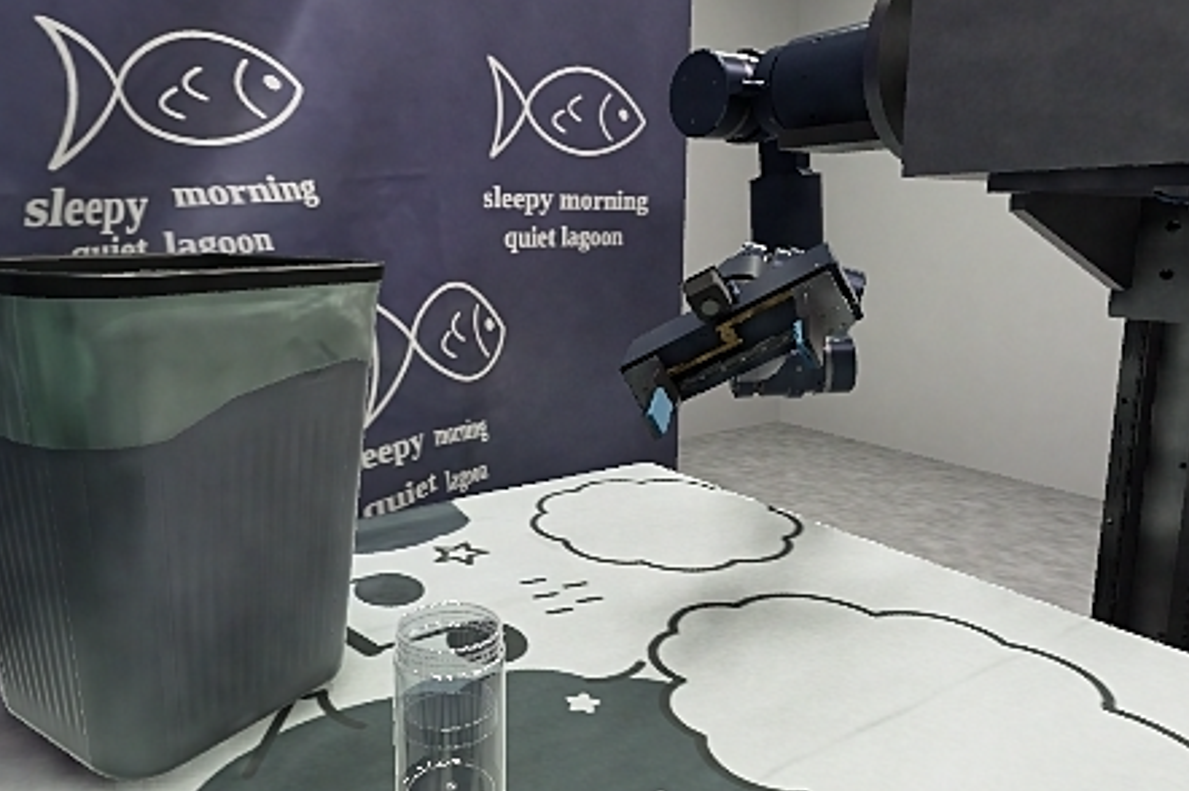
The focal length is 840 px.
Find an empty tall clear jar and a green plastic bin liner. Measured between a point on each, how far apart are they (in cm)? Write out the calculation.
Empty tall clear jar: pixel (458, 751), depth ≈ 42.2 cm
Green plastic bin liner: pixel (20, 372), depth ≈ 40.9 cm
Offset in the image plane ≈ 28.5 cm
Depth offset = 42.2 − 40.9 = 1.3 cm
Distance = √(offset in the image plane² + depth offset²) = √(28.5² + 1.3²) = 28.5 cm
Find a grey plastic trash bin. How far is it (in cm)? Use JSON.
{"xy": [192, 563], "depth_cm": 45.5}
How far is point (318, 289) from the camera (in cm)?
48.9
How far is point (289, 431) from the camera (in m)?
0.494
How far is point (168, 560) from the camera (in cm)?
44.2
